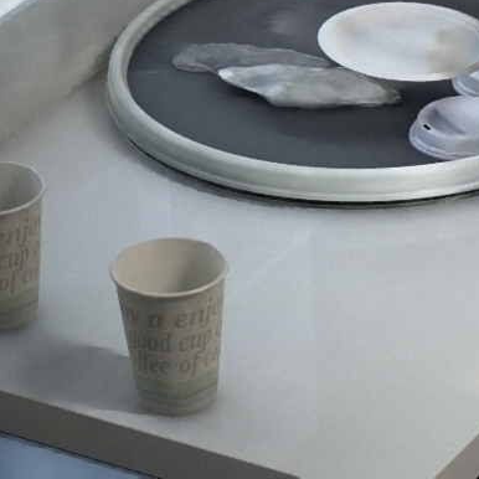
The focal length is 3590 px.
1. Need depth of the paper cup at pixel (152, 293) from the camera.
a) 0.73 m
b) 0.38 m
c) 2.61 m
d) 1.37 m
c
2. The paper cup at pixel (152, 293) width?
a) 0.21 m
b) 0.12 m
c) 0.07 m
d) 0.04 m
c
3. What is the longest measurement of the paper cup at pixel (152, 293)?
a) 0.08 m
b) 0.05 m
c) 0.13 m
c
